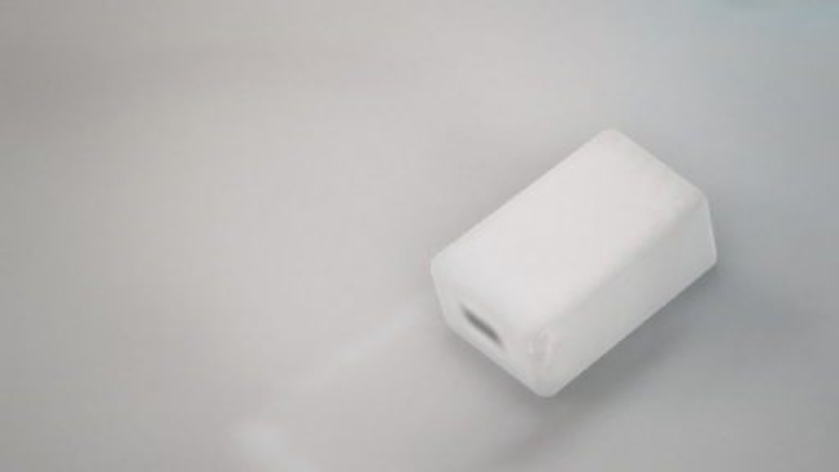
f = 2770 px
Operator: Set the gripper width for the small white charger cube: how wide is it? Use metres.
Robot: About 0.039 meters.
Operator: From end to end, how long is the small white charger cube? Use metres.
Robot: About 0.058 meters.
